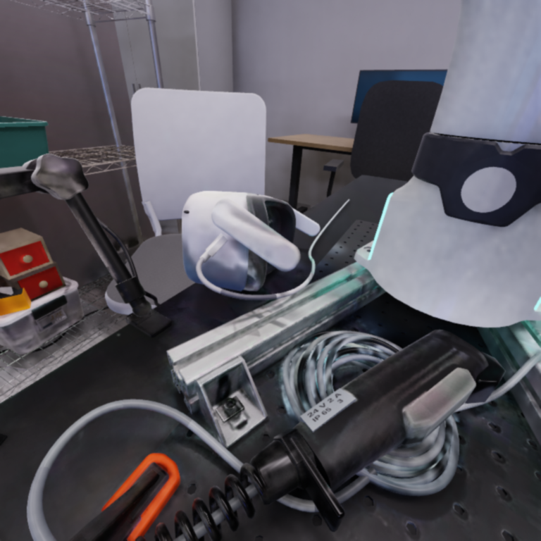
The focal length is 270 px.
- Which is more close to camera, the white headset at [228, 241] or the grey cable at [37, 533]?
= grey cable
- What is the depth value of the spot at pixel [246, 173]? In centimeters, please. Number only.
= 100.5
- Guess how far the spot at pixel [151, 416] is from the lens. In centimeters, please. Number only.
= 21.9
- Checking: how far is the spot at pixel [301, 399] from my camera right now? In centimeters, please. Number only.
= 21.7
- Say how far the spot at pixel [246, 173] is from the white headset at [228, 241]. In centimeters, please. Number only.
= 81.4
- distance from camera to the spot at pixel [532, 18]? In centimeters, please. Number only.
= 15.7
- what is distance of the spot at pixel [478, 380] to the camera
In centimeters, please. Number only.
= 20.0
